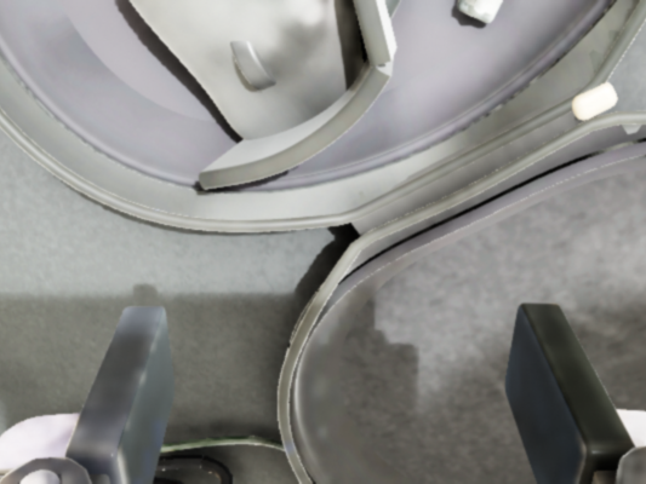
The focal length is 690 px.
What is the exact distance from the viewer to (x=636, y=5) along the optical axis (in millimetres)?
172

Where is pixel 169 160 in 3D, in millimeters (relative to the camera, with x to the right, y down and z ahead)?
(-49, -26, 219)

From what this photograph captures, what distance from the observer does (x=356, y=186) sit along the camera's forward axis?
0.205 metres

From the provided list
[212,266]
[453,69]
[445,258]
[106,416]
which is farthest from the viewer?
[212,266]

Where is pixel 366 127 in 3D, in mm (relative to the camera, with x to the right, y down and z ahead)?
(14, -36, 214)

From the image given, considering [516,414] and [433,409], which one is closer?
[516,414]

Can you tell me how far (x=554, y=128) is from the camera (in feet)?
0.610

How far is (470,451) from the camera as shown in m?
0.267

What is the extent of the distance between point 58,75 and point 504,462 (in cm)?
21.3

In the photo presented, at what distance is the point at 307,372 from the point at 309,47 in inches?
4.77

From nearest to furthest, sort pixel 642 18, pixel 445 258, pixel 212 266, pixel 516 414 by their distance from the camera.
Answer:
pixel 516 414 < pixel 642 18 < pixel 445 258 < pixel 212 266

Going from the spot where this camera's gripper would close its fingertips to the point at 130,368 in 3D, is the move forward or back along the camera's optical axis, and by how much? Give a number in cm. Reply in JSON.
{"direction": "back", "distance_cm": 2.8}

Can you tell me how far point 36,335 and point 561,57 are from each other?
0.217 m

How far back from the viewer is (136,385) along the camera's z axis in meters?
0.105

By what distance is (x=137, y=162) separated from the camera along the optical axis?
212 mm

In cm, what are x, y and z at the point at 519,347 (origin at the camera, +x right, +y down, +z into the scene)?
(3.6, 1.9, 12.6)

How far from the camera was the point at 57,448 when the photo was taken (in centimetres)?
9.7

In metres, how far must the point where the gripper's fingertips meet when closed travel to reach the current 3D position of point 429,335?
0.114

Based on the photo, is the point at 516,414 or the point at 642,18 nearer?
the point at 516,414

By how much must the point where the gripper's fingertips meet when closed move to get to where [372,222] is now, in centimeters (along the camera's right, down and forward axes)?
(1.2, -2.3, 7.0)

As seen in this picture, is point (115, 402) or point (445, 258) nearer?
point (115, 402)

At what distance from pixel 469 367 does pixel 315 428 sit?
62 millimetres

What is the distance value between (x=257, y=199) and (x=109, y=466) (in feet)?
0.408

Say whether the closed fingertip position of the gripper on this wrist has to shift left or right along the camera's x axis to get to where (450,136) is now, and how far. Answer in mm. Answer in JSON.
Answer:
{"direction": "right", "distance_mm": 34}

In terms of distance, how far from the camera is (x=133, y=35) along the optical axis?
0.698 feet

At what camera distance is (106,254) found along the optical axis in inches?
9.97

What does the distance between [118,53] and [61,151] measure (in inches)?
1.44
